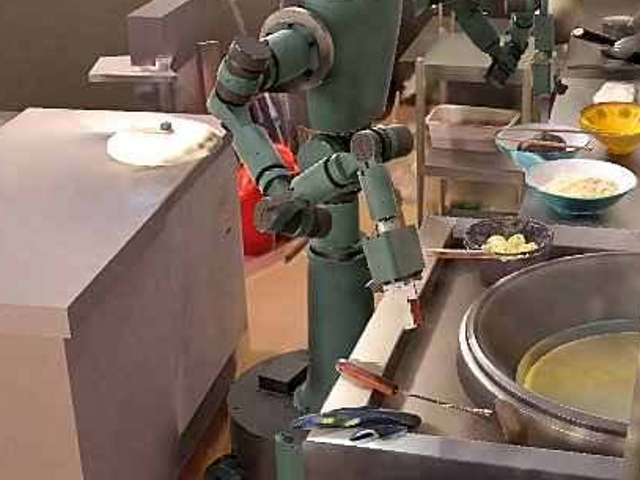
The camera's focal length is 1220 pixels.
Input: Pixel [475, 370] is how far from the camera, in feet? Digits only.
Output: 6.6
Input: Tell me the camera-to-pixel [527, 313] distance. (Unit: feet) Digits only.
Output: 7.5
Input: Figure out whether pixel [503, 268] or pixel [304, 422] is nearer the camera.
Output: pixel [304, 422]
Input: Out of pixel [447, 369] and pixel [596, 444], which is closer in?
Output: pixel [596, 444]
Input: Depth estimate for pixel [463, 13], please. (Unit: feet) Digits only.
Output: 9.7
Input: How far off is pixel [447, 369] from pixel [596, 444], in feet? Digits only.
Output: 1.2
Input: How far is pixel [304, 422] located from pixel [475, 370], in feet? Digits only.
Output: 1.1
